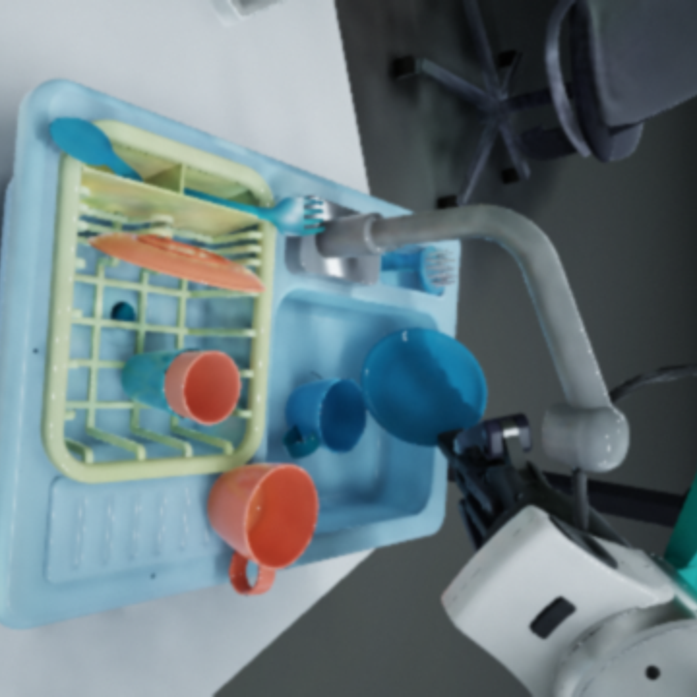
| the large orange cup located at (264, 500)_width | 2.3 inches |
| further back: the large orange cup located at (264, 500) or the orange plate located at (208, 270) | The large orange cup |
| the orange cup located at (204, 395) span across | 1.7 inches |
